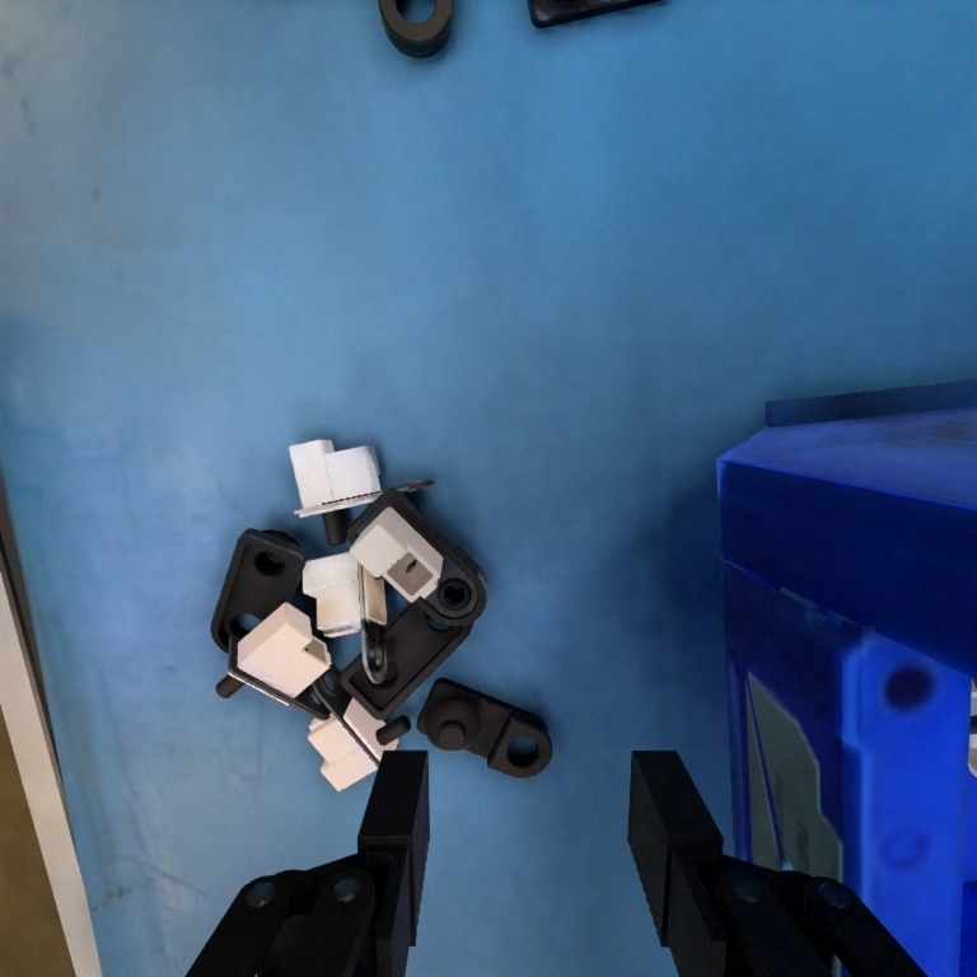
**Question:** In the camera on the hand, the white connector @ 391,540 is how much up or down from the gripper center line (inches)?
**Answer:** 1.3 inches up

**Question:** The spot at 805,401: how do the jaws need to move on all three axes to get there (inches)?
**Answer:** 3.6 inches to the right, then 2.7 inches up, then 3.4 inches forward

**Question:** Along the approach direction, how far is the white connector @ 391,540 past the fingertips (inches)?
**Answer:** about 2.0 inches

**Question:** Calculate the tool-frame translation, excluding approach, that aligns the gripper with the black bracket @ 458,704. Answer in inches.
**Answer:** 0.7 inches to the left, then 1.1 inches down

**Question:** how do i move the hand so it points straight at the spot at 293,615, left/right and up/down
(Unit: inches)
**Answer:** 2.6 inches to the left, then 0.2 inches up

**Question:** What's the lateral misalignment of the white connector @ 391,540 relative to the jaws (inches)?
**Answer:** 1.3 inches to the left

